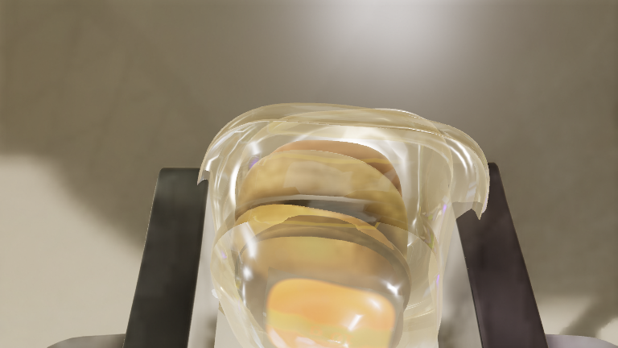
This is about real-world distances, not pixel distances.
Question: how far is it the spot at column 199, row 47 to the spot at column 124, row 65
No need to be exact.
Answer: The Euclidean distance from the spot at column 199, row 47 to the spot at column 124, row 65 measures 2 centimeters.

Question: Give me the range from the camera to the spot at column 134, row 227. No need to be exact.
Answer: In camera coordinates, the spot at column 134, row 227 has a depth of 19 centimeters.

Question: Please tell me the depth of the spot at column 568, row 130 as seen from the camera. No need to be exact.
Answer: The photo places the spot at column 568, row 130 at a depth of 17 centimeters.

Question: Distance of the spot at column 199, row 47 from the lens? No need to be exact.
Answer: Seen from the camera, the spot at column 199, row 47 lies at a depth of 16 centimeters.

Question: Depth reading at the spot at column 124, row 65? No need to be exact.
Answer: From the lens, the spot at column 124, row 65 is about 16 centimeters away.

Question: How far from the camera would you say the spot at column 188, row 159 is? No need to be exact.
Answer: The camera is separated from the spot at column 188, row 159 by 18 centimeters.

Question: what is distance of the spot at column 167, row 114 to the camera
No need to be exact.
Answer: The spot at column 167, row 114 appears at a camera distance of 17 centimeters.

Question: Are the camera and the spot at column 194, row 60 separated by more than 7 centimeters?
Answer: Yes

